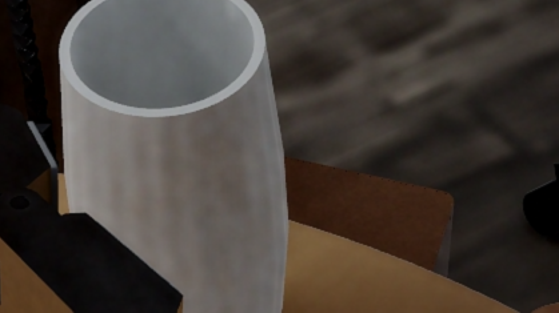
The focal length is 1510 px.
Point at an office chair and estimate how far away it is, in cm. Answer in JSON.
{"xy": [538, 208], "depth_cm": 159.1}
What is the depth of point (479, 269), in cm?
158.9
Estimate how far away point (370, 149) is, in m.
1.726
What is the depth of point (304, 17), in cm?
189.8
